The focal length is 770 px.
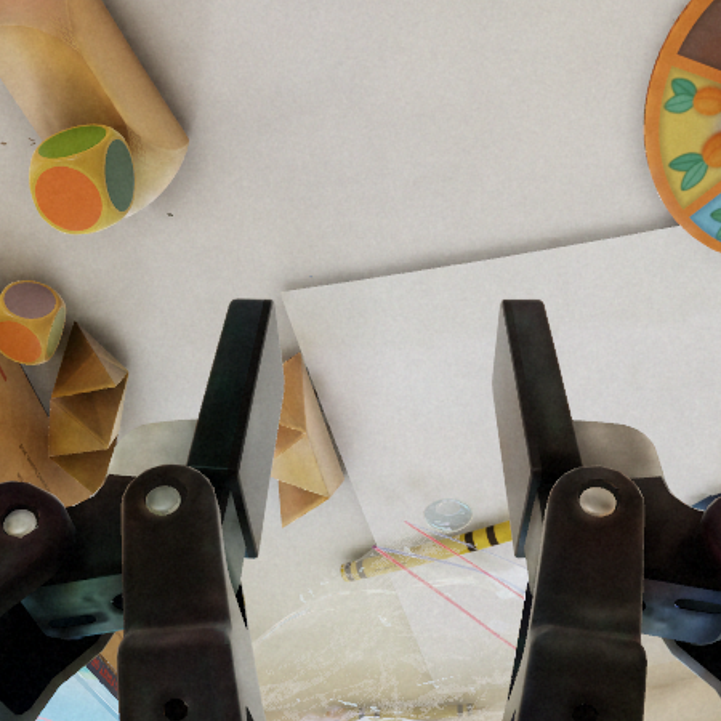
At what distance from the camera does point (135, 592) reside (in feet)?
0.269

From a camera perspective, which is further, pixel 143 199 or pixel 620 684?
pixel 143 199

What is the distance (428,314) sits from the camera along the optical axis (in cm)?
22.5

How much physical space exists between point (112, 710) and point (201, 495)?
0.276m

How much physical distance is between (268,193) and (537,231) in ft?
0.246

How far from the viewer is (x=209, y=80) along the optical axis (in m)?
0.182

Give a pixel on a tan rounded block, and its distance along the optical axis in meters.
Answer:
(39, 18), 0.152 meters

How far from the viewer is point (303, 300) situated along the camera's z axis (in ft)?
0.735

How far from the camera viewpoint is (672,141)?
182mm

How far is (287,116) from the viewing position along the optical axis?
0.188m

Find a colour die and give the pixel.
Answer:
[79, 188]

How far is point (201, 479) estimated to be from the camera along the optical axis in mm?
94

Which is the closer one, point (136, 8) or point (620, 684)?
point (620, 684)

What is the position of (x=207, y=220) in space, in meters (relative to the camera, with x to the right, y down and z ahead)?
(-0.043, -0.038, 0.210)

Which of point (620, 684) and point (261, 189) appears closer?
point (620, 684)

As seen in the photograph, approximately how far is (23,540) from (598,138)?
0.537 ft

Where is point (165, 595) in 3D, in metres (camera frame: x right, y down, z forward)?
(-0.021, 0.027, 0.082)

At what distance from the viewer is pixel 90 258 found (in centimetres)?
22.2

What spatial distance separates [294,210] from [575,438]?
12.6cm
